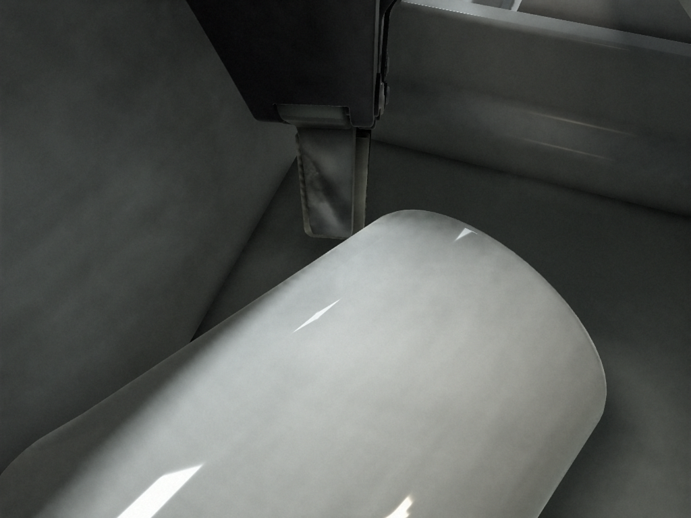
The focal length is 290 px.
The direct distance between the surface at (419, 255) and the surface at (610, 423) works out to 13 cm.
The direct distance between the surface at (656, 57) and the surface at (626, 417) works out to 16 cm.
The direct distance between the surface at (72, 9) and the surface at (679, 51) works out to 23 cm.
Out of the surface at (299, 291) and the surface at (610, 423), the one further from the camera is the surface at (610, 423).
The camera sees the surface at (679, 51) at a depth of 13 cm.
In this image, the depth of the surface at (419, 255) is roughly 6 cm.
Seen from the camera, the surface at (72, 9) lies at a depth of 5 cm.
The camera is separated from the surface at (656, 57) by 13 cm.
